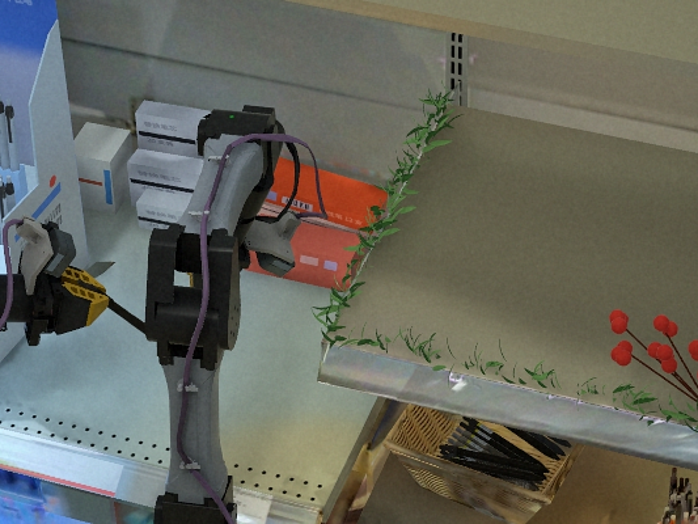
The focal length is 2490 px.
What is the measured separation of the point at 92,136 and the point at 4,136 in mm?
271

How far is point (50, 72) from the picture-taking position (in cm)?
303.6

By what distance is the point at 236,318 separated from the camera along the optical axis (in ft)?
8.683

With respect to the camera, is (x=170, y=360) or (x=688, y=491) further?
(x=688, y=491)

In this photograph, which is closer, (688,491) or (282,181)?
(688,491)

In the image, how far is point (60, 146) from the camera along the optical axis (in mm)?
3114

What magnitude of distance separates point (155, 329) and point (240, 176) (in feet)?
0.652

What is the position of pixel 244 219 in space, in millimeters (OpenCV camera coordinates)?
(-120, -49, 2858)

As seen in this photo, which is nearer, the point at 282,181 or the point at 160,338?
the point at 160,338

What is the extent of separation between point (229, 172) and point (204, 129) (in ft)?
0.276

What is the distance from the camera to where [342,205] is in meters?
3.226

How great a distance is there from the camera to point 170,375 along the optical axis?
265.6 centimetres

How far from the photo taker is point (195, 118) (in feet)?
10.757

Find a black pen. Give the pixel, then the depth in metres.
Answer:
(500, 459), 3.130 metres

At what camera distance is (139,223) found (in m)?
3.322

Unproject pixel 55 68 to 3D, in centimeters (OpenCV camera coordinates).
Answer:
(-36.0, -23.7, 304.5)

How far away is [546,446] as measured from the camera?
3160 millimetres

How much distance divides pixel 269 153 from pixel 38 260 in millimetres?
297
